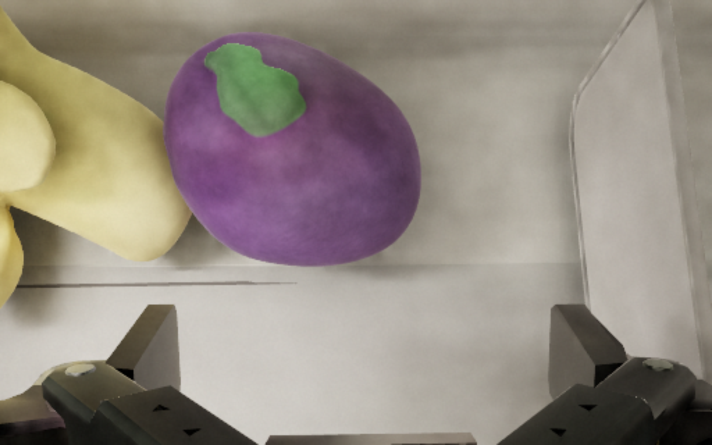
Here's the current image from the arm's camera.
Input: With the gripper opened to 100 mm, will the purple plushy near 284,117 fit between the fingers?
Output: Yes.
